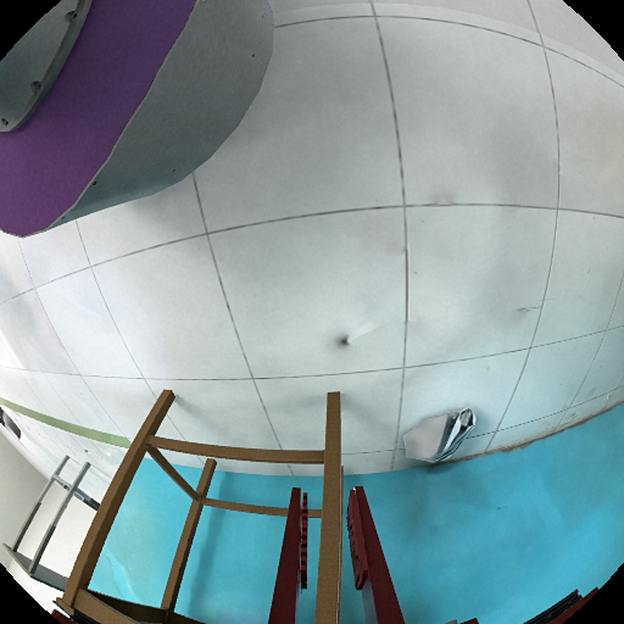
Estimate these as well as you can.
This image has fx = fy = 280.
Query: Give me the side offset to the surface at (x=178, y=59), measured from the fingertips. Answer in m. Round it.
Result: left by 0.12 m
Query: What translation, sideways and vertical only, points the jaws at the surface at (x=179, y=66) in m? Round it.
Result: left by 0.12 m / up by 0.29 m
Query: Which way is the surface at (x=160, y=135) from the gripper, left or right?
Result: left
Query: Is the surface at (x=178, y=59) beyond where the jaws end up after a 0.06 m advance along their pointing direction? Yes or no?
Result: yes
